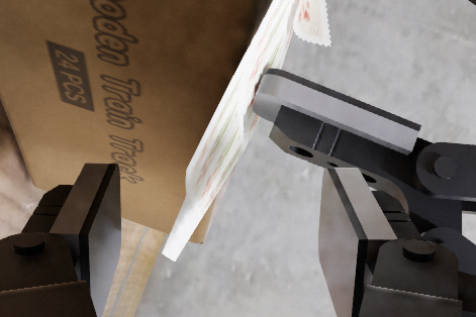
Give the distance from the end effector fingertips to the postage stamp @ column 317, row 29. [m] 0.061
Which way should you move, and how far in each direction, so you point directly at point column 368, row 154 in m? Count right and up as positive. 0.034, 0.008
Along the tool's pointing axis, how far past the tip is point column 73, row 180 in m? 0.095
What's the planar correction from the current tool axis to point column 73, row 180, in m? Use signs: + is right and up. -0.050, -0.030
